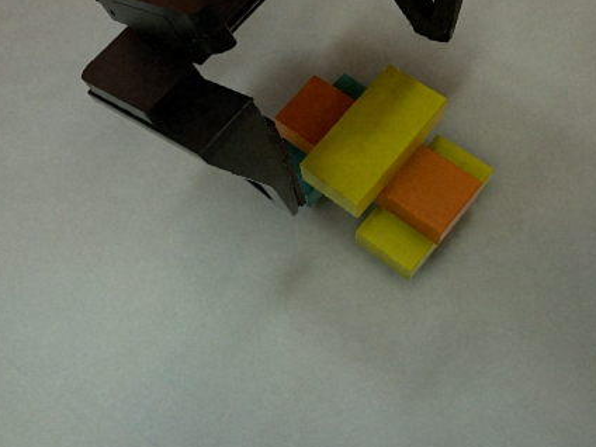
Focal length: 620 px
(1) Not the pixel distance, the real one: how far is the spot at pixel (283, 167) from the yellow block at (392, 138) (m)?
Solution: About 0.068 m, straight-line.
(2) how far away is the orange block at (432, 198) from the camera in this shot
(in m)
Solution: Estimated at 0.251 m.
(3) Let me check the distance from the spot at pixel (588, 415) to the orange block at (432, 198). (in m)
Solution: 0.102 m
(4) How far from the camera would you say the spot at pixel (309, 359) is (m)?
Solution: The camera is 0.261 m from the spot at pixel (309, 359).
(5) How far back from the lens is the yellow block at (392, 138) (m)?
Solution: 0.246 m or so.
